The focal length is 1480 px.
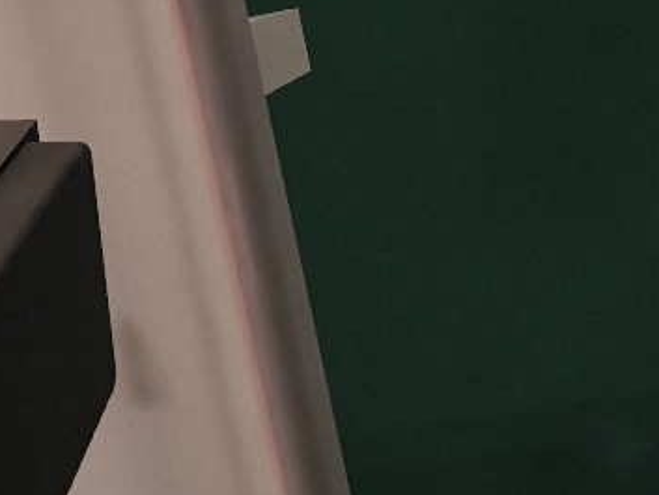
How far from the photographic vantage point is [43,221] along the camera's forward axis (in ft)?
0.220

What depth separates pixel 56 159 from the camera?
0.237 feet

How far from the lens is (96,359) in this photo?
7.6 cm

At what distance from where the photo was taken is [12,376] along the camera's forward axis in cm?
6.3

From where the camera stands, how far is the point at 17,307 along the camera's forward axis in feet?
0.208

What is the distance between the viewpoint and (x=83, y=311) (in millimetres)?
74

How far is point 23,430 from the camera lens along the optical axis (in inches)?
2.54

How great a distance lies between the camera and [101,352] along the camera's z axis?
7.7 centimetres
